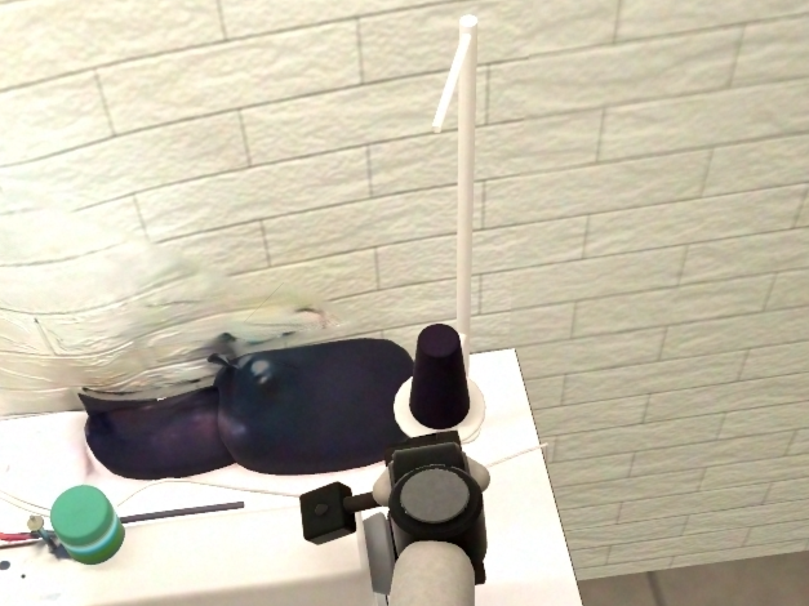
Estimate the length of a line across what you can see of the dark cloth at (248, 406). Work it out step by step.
True size ~ 13.6 cm
Opposite edges: (243, 354), (255, 471)
Size in pixels = sqrt((255 - 243)**2 + (471 - 354)**2) = 118 px
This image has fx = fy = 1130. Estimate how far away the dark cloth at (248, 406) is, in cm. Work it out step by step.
Depth = focal length * true size / size in pixels = 1130 * 13.6 / 118 = 130.2 cm
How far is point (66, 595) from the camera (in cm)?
101.1
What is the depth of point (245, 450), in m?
1.27
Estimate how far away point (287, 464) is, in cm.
127.9
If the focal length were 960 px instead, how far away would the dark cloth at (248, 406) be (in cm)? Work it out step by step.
Depth = focal length * true size / size in pixels = 960 * 13.6 / 118 = 110.6 cm
